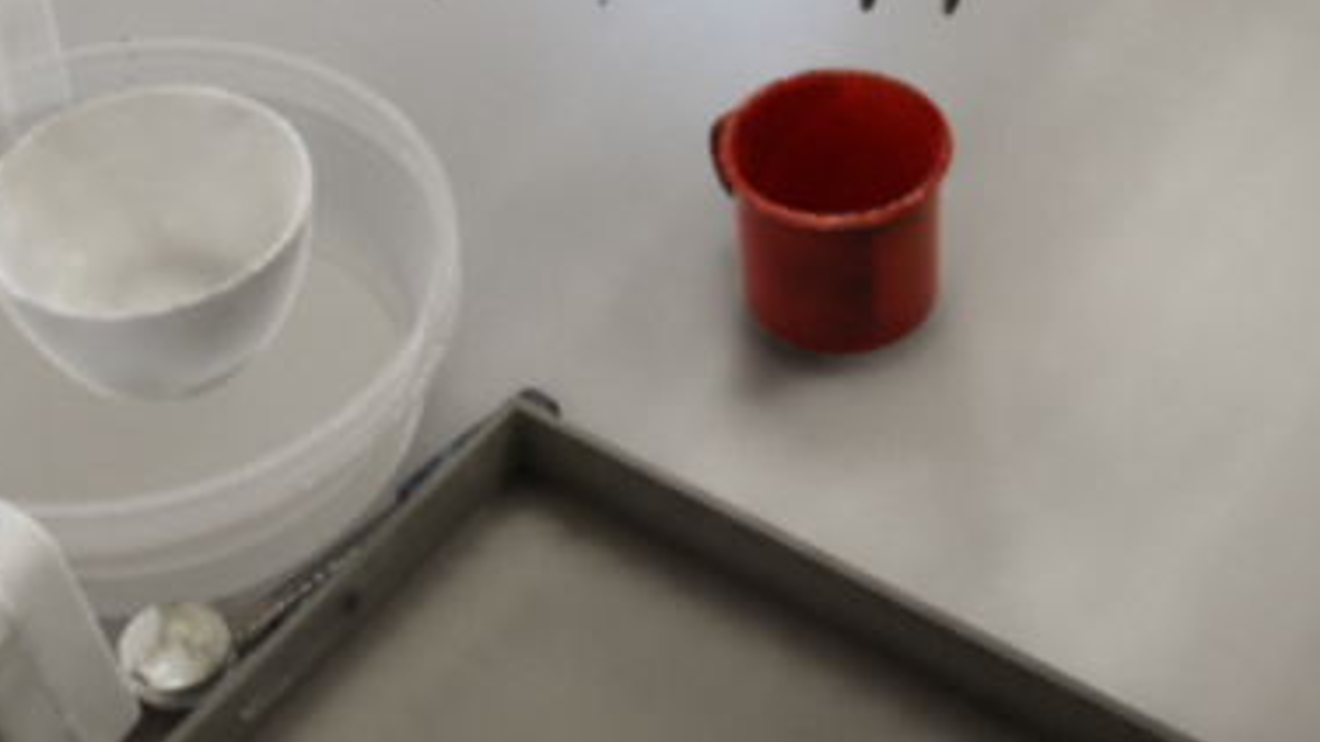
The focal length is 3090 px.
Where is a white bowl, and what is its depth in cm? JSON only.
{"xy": [166, 281], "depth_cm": 124.8}
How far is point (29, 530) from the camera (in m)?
1.015
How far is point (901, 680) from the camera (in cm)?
109.5
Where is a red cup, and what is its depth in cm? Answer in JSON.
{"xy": [810, 222], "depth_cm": 117.2}
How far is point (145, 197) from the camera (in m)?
1.249
